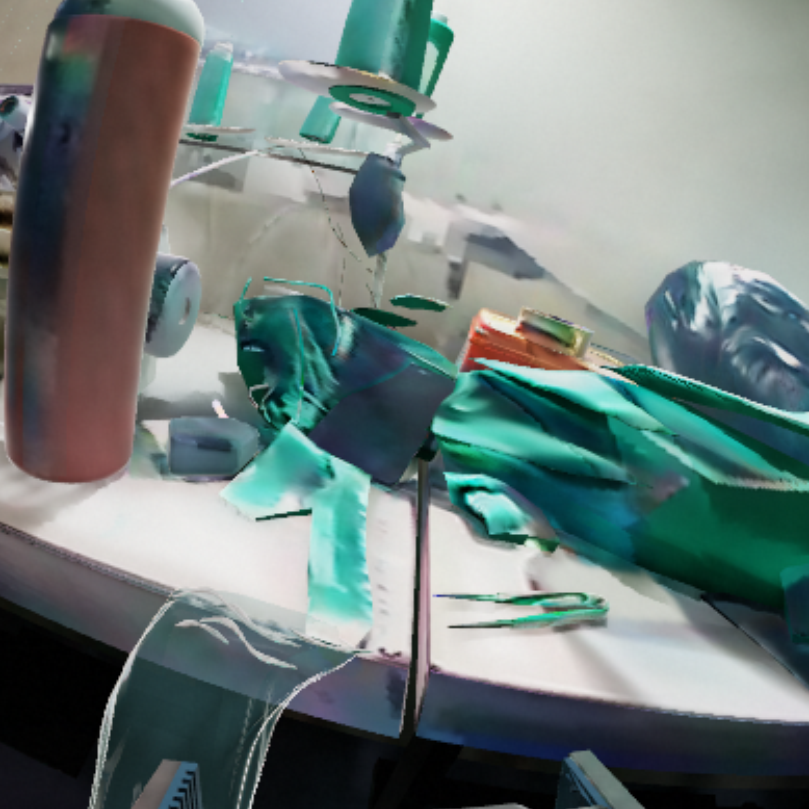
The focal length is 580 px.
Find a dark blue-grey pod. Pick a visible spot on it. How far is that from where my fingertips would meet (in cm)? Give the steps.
Where the fingertips would meet: pixel (380, 808), depth ≈ 12.2 cm
Dark blue-grey pod: pixel (379, 236), depth ≈ 61.1 cm
Forward = object depth − fingertip depth = 61.1 − 12.2 = 48.9 cm
Right of the fingertips ≈ 3.4 cm
Down from the fingertips ≈ -30.9 cm
Straight-line distance = √(forward² + right² + down²) = √(48.9² + 3.4² + (-30.9)²) = 57.9 cm
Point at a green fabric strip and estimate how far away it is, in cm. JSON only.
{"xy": [335, 516], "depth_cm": 33.9}
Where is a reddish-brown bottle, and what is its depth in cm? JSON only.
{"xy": [84, 123], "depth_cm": 22.8}
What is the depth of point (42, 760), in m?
0.766
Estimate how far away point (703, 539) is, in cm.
34.7
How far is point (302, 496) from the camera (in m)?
0.353
